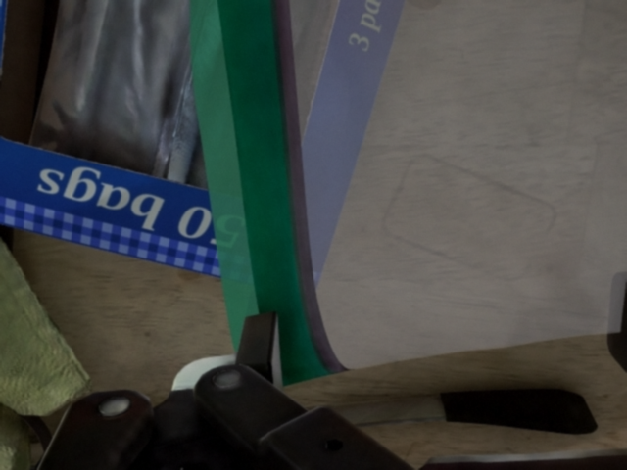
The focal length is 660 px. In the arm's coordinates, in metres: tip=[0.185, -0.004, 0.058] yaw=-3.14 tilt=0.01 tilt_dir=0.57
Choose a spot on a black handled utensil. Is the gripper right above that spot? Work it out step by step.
Black handled utensil: at (521, 404)
Going straight down, the gripper lands at: (386, 161)
Offset right in the picture: about 0.063 m
Offset up in the picture: about -0.119 m
Picture right, in the arm's axes = (cos(yaw), sin(yaw)) = (cos(-3.14), sin(-3.14)) = (-1.000, -0.002)
Picture up, in the arm's axes = (-sin(yaw), cos(yaw)) = (0.002, -1.000)
Move = offset right * picture right + offset up * picture up = 0.063 * (-1.000, -0.002) + (-0.119) * (0.002, -1.000) = (-0.063, 0.119) m
New position = tip + move = (0.185, -0.004) + (-0.063, 0.119) = (0.122, 0.115) m
Distance to move = sqrt((-0.063)^2 + 0.119^2) = 0.135 m
Lined up (within 0.02 m)? 0.135 >= 0.02, so no
